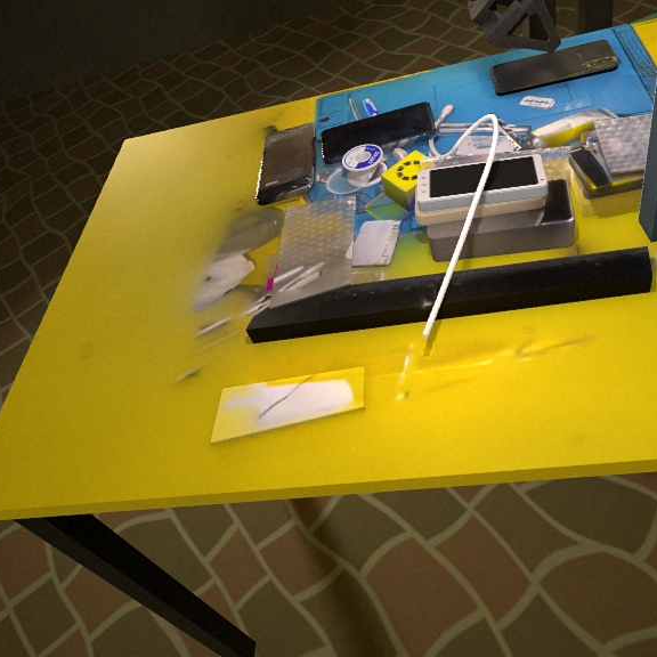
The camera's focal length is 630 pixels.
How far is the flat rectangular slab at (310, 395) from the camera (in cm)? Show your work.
Real span ≈ 15.8 cm
Edges: (215, 417), (364, 383)
Apparent span = √((364 − 215)² + (417 − 383)²) = 153 px
Distance = focal length × real span / apparent span = 630 × 15.8 / 153 = 65.1 cm
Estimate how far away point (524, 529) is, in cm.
123.3
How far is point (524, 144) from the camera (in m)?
0.807
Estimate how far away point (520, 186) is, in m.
0.658
